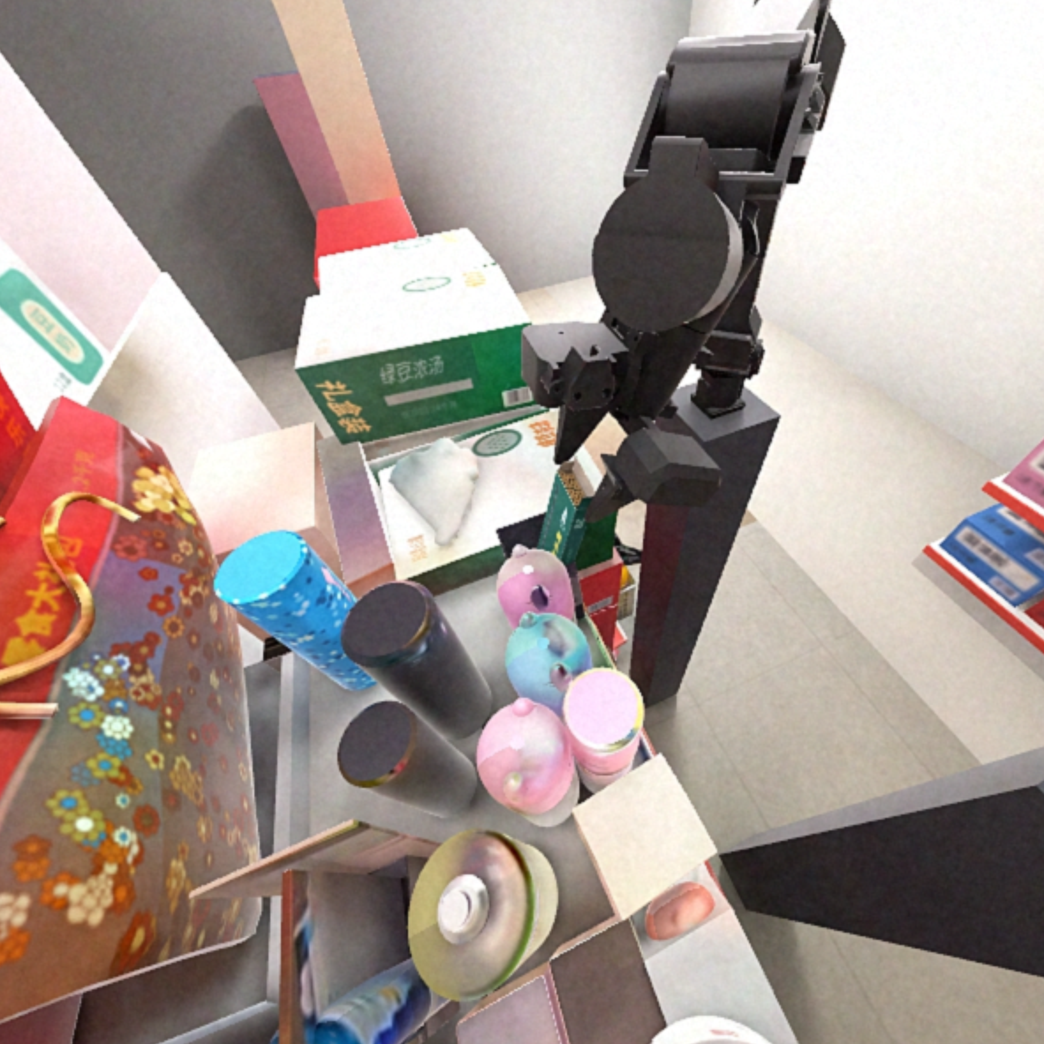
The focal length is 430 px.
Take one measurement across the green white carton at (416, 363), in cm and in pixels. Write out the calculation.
True size ≈ 23.3 cm
Endpoints: (401, 280), (428, 429)
Size in pixels = sqrt((428 - 401)^2 + (429 - 280)^2) = 151 px
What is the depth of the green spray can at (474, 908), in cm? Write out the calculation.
True size ≈ 7.1 cm
Endpoints: (427, 862), (526, 960)
Size in pixels = sqrt((526 - 427)^2 + (960 - 862)^2) = 139 px
Distance from the camera = focal length * true size / size in pixels = 430 * 7.1 / 139 = 22.0 cm
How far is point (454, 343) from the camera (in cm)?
54.2
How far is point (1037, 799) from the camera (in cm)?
35.7
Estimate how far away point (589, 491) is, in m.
0.35
